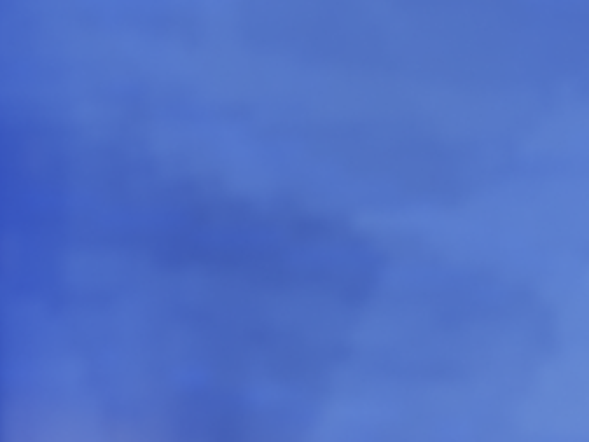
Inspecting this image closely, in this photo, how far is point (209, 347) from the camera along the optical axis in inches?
3.42

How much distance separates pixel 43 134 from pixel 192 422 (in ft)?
0.133

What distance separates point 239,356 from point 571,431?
0.034 meters

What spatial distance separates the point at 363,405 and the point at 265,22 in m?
0.045

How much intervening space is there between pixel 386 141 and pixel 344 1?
0.013m

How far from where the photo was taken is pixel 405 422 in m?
0.090

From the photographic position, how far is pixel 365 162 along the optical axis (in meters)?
0.070

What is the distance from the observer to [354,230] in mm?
75

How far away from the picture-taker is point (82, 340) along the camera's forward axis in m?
0.089

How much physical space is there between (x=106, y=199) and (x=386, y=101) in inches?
1.09

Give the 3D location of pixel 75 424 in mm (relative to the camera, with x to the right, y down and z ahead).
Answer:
(-27, 25, 99)

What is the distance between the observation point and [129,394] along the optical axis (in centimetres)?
9.3

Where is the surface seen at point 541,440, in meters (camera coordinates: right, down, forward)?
(0.025, 0.023, 0.089)

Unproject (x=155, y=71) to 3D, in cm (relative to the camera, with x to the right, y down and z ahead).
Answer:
(-1.2, -1.2, 6.7)

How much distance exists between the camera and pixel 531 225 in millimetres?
73

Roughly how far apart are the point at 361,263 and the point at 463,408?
0.071 feet

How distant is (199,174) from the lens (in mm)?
73

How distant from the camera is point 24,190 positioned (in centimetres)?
7.6
